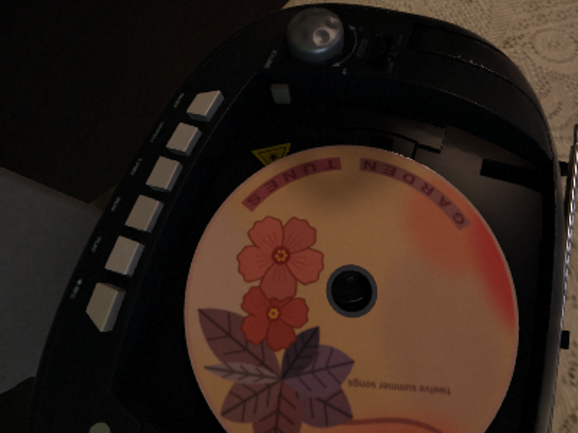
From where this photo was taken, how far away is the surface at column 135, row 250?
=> Roughly 4.5 inches.
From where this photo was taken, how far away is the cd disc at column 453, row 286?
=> Roughly 4.3 inches.
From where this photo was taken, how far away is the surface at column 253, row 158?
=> Roughly 5.7 inches.
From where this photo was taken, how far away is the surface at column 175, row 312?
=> Roughly 5.1 inches.
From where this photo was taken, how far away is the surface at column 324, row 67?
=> Roughly 5.2 inches.
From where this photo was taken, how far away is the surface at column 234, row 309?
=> Roughly 4.4 inches.
